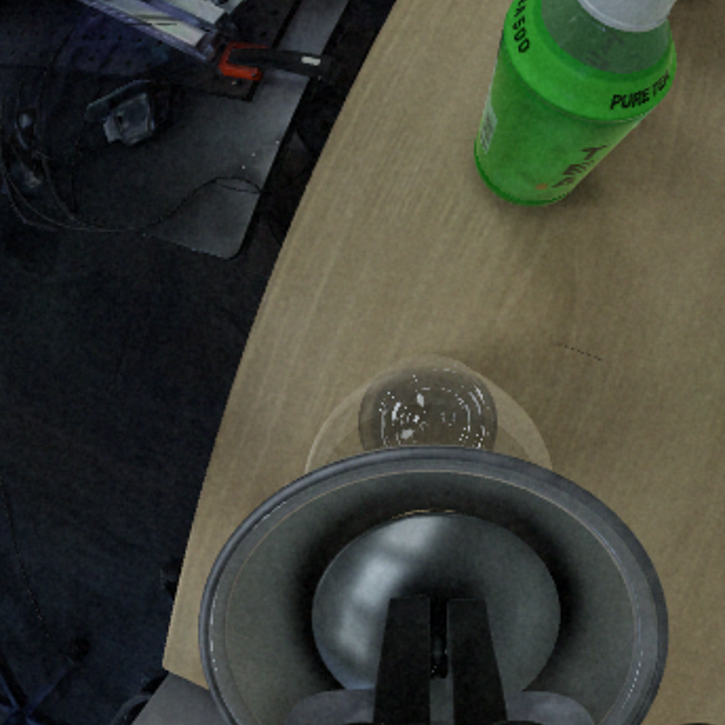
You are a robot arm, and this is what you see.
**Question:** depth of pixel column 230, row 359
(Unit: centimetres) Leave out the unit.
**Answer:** 120.1

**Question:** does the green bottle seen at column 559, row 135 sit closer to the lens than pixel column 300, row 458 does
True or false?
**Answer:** true

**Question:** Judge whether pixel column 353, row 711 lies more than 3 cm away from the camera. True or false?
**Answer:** true

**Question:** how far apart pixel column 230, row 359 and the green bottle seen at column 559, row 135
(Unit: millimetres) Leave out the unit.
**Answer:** 1086

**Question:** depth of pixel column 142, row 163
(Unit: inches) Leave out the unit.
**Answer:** 17.4

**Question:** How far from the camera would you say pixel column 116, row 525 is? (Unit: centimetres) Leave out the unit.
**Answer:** 127.3

